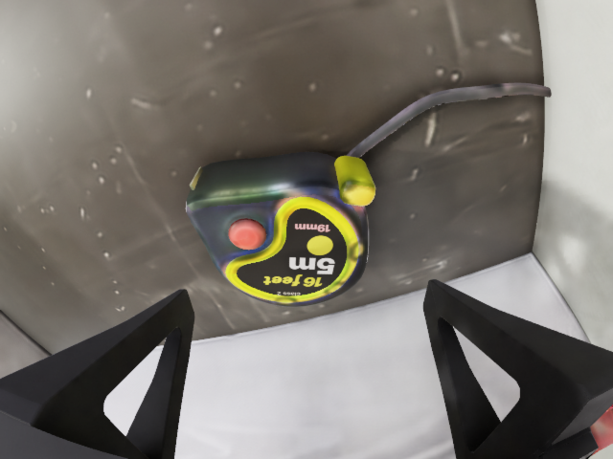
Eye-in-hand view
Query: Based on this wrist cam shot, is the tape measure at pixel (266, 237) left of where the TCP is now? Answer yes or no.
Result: Yes
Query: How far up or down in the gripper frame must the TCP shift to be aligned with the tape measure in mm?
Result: Up 14 mm
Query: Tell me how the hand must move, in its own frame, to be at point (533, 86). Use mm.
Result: Right 107 mm; up 83 mm; forward 41 mm
